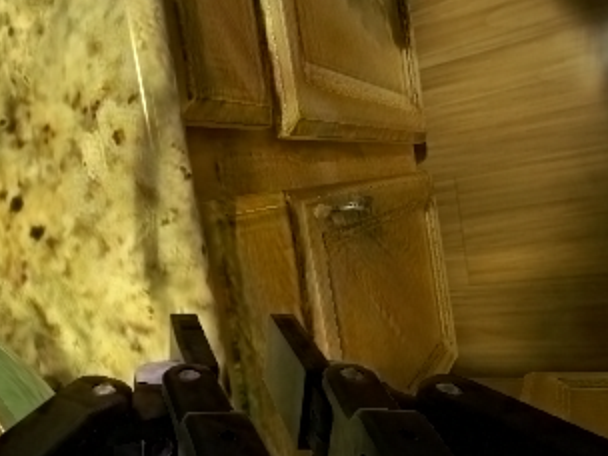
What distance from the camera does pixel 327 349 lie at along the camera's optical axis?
0.516 meters

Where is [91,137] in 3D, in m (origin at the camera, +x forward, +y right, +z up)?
(0.288, -0.109, 0.046)

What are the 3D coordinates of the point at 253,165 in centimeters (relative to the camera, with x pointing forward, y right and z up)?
(47.8, -4.5, 4.8)

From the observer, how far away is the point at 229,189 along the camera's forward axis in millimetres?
435

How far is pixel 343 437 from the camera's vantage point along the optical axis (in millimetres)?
117

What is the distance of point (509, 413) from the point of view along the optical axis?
127 millimetres

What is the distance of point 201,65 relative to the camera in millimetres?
361

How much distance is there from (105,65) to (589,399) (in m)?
0.825

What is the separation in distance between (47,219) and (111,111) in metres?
0.073

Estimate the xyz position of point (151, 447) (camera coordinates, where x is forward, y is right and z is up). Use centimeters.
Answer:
(11.4, -3.1, -4.5)

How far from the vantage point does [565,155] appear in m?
1.082

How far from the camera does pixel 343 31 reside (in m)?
0.688

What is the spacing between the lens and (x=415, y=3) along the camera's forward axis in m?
1.130

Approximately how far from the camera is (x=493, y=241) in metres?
1.126
